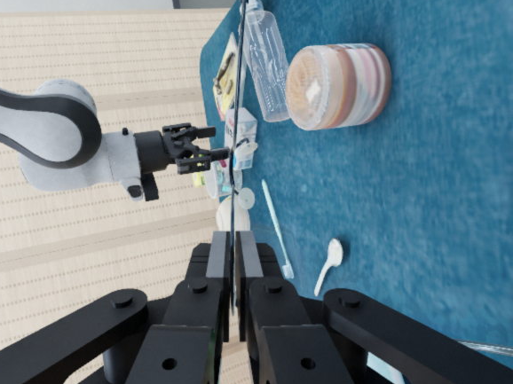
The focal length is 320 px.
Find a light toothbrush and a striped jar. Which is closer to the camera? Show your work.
Light toothbrush: at (287, 272), depth ≈ 55.9 cm
Striped jar: at (359, 67), depth ≈ 28.8 cm
Depths: 28.8 < 55.9
Answer: striped jar
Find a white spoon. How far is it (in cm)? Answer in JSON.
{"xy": [336, 250], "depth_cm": 42.7}
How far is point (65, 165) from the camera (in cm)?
43.0
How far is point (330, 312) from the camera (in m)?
0.075
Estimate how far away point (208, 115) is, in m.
0.886
